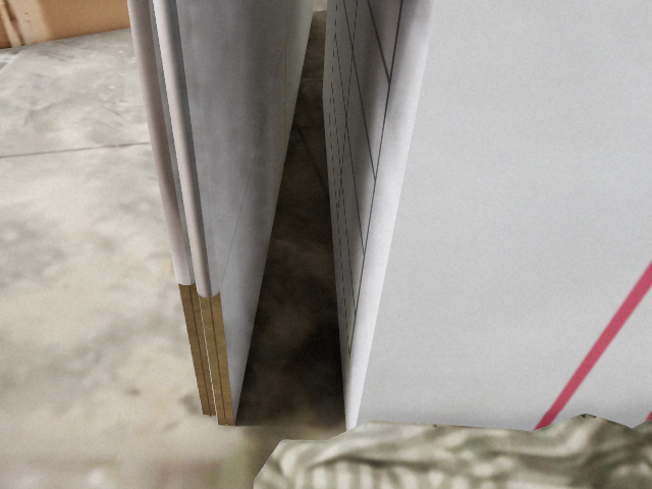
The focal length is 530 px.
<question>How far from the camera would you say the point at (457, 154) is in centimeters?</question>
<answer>15.8 centimetres</answer>
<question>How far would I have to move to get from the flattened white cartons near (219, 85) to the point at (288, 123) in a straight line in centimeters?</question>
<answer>33.3 centimetres</answer>
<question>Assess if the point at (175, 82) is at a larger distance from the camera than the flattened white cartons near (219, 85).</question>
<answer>no</answer>
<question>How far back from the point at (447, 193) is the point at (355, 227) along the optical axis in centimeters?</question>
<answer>12.0 centimetres</answer>
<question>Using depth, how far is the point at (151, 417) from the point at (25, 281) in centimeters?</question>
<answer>15.5 centimetres</answer>
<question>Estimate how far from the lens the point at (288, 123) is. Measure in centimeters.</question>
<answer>52.2 centimetres</answer>
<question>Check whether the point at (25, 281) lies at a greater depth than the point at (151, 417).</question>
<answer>yes</answer>
